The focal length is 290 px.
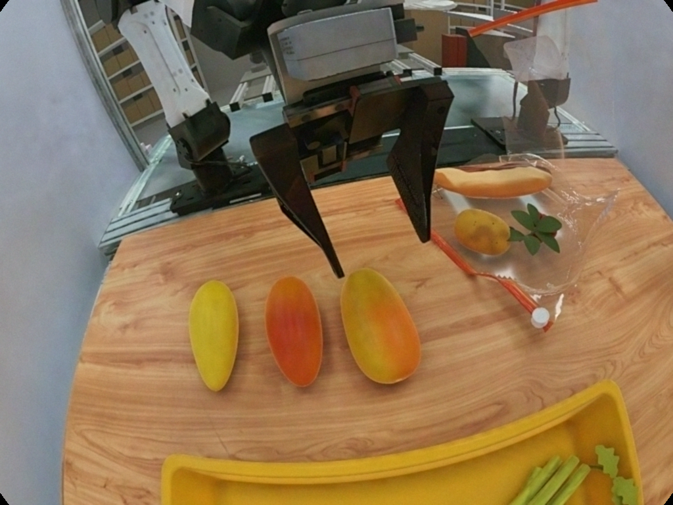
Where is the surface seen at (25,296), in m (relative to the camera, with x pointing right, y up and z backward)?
(-0.496, -0.071, -0.253)

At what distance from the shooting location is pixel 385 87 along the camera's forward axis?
139 mm

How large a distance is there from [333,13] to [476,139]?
1.640 ft

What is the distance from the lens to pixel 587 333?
0.23 meters

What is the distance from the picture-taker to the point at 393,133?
1.738 feet

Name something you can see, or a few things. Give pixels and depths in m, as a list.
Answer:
- red orange fake mango [296, 355]: 0.230 m
- yellow fake food [484, 236]: 0.285 m
- yellow fake mango [212, 307]: 0.263 m

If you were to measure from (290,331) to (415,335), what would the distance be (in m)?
0.11

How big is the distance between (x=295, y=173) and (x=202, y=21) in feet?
0.58

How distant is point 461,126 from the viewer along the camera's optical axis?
526mm

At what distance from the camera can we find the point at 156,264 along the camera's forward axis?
0.39 meters

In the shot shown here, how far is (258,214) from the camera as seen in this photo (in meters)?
0.42

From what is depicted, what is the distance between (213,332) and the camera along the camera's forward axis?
248 mm

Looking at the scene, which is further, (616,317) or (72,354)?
(72,354)

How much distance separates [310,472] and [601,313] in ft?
1.16

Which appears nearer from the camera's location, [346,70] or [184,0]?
[346,70]

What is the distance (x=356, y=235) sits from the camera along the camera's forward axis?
36.6 centimetres

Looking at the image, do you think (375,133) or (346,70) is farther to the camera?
(375,133)

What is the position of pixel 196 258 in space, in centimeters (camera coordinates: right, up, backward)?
(-20.5, -0.9, -38.2)
